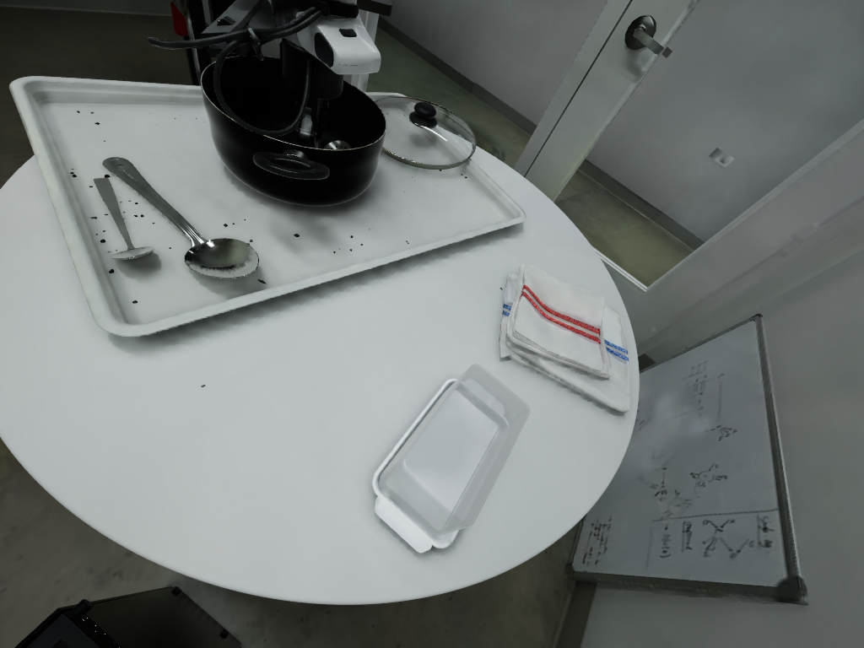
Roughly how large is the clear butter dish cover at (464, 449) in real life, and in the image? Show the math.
True span: about 15.0 cm
Edges: (413, 517), (510, 390)
Span in the image = sqrt((510 - 413)^2 + (517 - 390)^2) = 160 px
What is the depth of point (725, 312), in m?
1.339
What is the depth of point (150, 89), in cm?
51.2
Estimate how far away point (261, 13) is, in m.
0.398
